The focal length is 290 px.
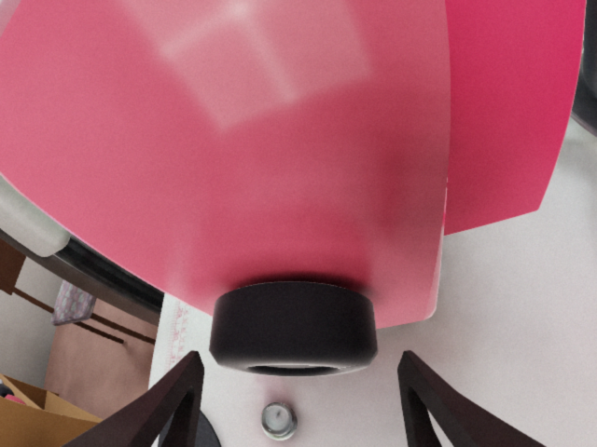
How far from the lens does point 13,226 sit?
0.248 metres

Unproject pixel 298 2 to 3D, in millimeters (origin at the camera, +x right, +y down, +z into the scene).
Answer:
(0, -35, 37)

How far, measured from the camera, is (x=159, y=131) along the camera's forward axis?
57 millimetres

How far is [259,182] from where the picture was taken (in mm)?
71

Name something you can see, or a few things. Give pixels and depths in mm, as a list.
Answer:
- small metal cylinder [273,412]: 185 mm

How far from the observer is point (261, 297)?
0.097 m

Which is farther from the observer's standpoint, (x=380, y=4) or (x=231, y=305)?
(x=231, y=305)

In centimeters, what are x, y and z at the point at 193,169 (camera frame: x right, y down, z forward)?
(-2.6, -1.3, 6.7)

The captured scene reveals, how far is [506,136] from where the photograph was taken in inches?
2.46

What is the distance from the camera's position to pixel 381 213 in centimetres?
8.1

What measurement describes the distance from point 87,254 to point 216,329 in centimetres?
49.0

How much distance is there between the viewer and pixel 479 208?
8.7 cm

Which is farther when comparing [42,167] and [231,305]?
[231,305]

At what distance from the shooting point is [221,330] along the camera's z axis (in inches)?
3.90

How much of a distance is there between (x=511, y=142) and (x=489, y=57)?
1.12 inches

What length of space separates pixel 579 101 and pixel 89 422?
165.0 cm

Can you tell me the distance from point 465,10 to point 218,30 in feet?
0.151
